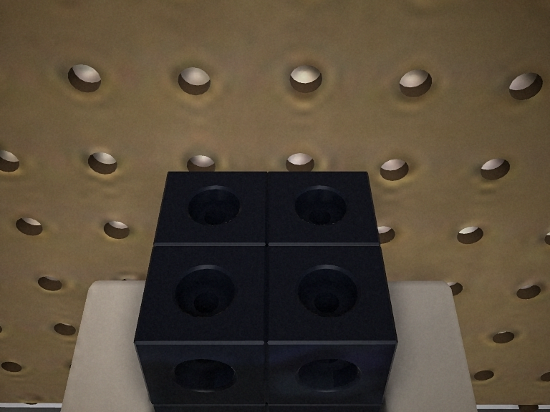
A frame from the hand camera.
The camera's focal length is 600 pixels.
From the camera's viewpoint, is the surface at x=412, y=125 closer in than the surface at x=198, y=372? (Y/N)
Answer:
N.
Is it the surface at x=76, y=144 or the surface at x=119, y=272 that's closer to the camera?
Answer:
The surface at x=76, y=144.
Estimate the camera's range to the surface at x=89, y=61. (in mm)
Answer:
About 134 millimetres.
